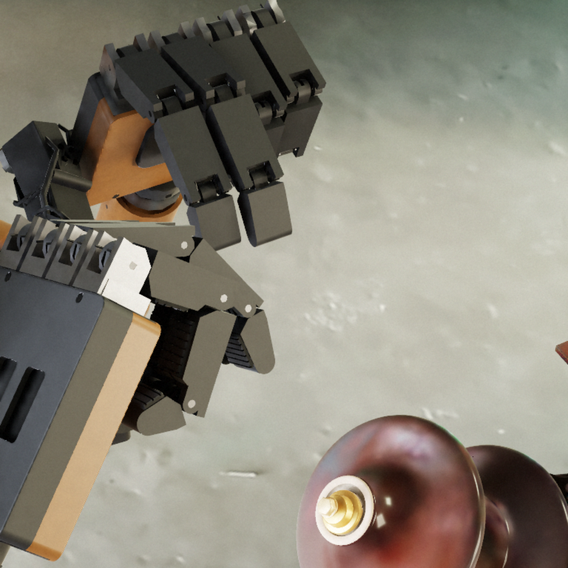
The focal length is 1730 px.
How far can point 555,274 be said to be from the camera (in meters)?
2.484

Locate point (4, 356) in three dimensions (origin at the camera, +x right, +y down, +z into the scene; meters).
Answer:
(-0.133, 0.035, 0.823)

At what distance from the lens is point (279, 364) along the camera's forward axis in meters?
2.316

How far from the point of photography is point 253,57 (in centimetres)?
102.1

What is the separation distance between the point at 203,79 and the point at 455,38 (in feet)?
6.504

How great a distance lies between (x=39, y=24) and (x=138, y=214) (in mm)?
1767

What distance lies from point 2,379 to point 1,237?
435 millimetres

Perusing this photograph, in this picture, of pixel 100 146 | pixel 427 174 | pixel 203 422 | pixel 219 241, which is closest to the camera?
pixel 219 241

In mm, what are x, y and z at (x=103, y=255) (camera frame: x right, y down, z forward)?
(-83, -13, 790)

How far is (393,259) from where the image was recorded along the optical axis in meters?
2.487

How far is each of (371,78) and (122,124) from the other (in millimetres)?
1819

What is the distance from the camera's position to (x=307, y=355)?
7.655 ft

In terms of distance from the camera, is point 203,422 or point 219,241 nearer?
point 219,241

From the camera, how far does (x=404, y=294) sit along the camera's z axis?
2.434 m

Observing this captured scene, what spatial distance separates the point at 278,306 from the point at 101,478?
39.4 cm

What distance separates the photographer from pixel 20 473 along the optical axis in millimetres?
765

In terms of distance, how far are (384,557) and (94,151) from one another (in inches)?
11.89

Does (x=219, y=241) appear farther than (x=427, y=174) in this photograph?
No

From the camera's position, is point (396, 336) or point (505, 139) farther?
point (505, 139)

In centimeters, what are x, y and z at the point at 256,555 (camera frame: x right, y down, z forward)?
(-3.3, 32.6, 207.5)

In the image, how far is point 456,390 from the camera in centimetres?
230.1

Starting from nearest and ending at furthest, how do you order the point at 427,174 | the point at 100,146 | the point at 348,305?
the point at 100,146
the point at 348,305
the point at 427,174

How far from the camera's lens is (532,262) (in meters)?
2.501
